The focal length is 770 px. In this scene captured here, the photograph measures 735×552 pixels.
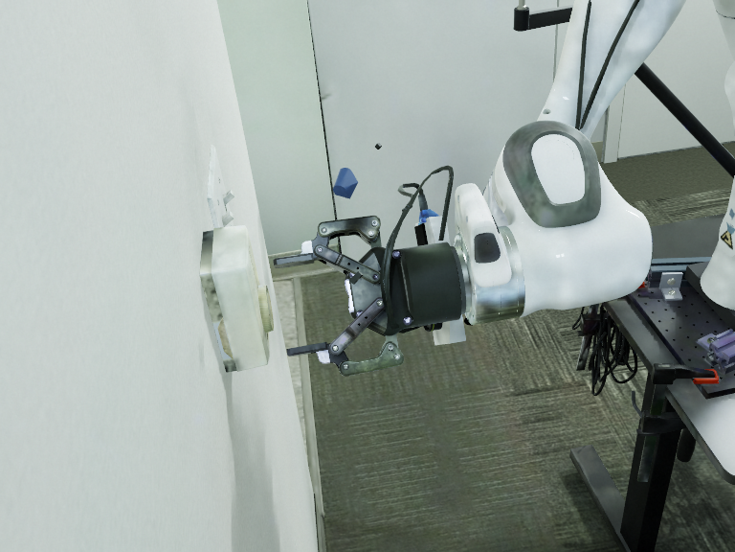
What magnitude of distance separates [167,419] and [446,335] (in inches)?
15.28

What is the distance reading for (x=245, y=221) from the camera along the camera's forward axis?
1121 millimetres

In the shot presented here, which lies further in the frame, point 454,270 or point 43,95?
point 454,270

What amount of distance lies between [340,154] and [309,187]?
157 mm

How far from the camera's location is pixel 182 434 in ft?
1.612

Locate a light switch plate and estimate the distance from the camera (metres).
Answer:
(215, 213), 0.777 metres

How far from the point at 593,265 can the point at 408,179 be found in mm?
1991

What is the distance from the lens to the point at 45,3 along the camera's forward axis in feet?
1.141

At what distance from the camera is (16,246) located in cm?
27.3

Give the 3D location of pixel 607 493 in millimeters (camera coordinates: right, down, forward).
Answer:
(573, 518, 1847)

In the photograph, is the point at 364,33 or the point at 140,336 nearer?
the point at 140,336

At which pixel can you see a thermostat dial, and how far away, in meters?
(262,298), 0.700 meters

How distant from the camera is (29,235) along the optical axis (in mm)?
286

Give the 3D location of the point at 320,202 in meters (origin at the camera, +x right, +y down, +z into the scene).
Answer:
(-0.163, -0.252, 2.663)

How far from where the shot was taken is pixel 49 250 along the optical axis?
12.00 inches

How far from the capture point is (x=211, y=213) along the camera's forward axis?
0.772 m

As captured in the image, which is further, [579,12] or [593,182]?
[579,12]

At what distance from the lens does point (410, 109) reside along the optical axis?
2508 millimetres

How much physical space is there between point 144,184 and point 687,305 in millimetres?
1134
